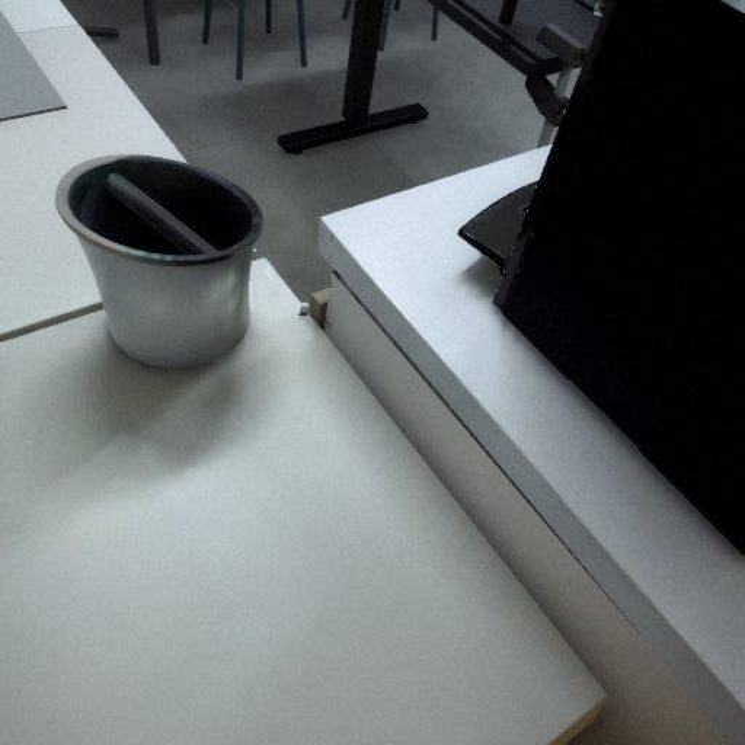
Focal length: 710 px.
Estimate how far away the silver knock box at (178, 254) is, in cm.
70.4
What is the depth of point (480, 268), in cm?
71.2
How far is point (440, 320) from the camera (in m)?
0.658
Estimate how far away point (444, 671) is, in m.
0.590
